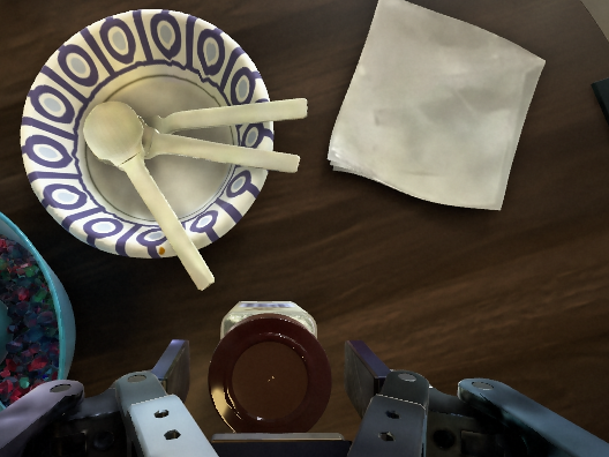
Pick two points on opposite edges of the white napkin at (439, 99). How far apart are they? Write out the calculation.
Real size ≈ 12.2 cm
Edge pixels: (408, 194), (465, 22)
Size in the image = √((465 − 408)² + (194 − 22)²) = 181 px
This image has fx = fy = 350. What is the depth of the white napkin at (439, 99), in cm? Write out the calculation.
Depth = focal length × real size ÷ size in the image = 350 × 12.2 ÷ 181 = 23.6 cm
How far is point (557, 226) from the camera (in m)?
0.235
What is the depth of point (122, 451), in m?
0.098
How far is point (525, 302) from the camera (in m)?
0.230
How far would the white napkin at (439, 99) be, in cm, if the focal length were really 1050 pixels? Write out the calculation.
Depth = focal length × real size ÷ size in the image = 1050 × 12.2 ÷ 181 = 70.8 cm
